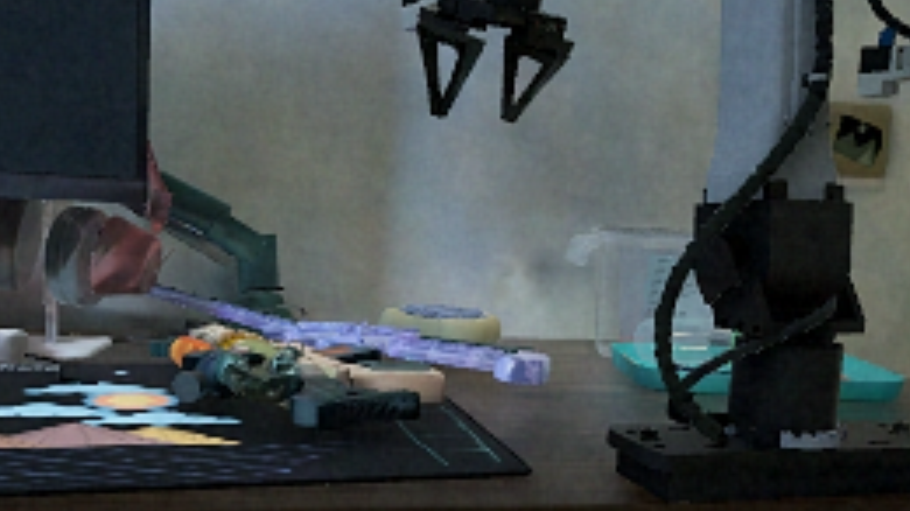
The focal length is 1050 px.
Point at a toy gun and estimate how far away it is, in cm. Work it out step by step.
Location: (341, 383)
Edge pixels: (175, 363), (440, 404)
Size in pixels = sqrt((440 - 175)^2 + (404 - 363)^2) = 268 px
Physical size: about 19.4 cm
Distance = focal length * physical size / size in pixels = 1050 * 19.4 / 268 = 76.0 cm
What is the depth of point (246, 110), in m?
1.126
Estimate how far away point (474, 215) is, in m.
1.195
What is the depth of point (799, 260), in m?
0.605
